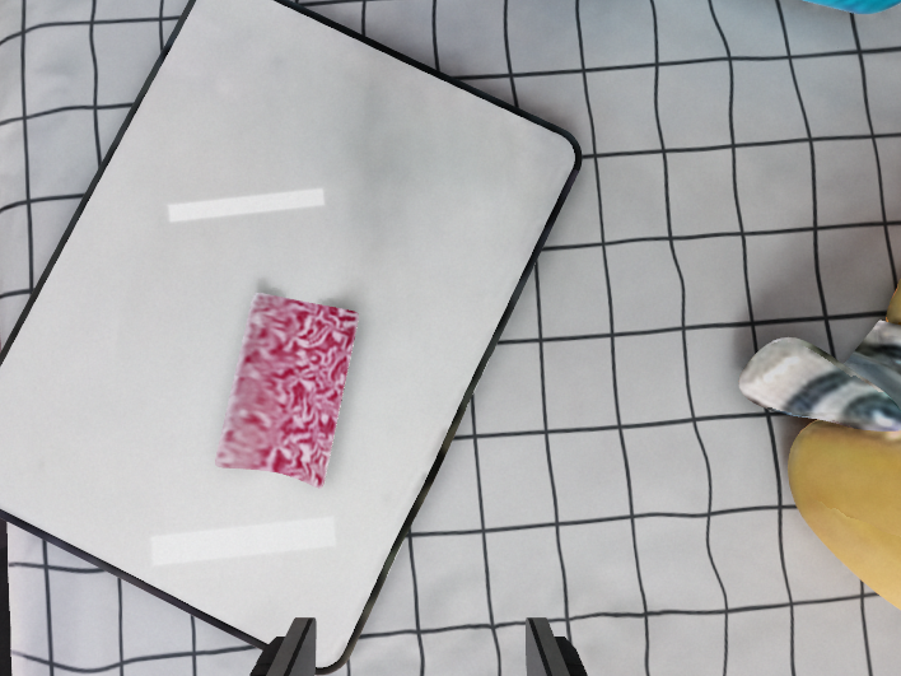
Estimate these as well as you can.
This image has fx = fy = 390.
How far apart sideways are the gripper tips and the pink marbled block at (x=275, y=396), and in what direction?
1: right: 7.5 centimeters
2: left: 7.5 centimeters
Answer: 2: left: 7.5 centimeters
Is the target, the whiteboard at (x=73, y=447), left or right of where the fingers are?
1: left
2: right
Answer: 1: left
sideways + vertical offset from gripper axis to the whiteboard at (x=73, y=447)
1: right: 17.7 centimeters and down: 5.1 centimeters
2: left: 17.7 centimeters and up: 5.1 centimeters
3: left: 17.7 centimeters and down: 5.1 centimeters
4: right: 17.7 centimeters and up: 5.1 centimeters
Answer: 2: left: 17.7 centimeters and up: 5.1 centimeters
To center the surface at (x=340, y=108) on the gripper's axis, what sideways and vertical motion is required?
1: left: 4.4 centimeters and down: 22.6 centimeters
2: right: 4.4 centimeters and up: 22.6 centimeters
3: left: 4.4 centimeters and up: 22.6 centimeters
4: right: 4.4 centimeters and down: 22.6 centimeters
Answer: 3: left: 4.4 centimeters and up: 22.6 centimeters
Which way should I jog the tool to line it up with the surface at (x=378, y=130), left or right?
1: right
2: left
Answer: 2: left
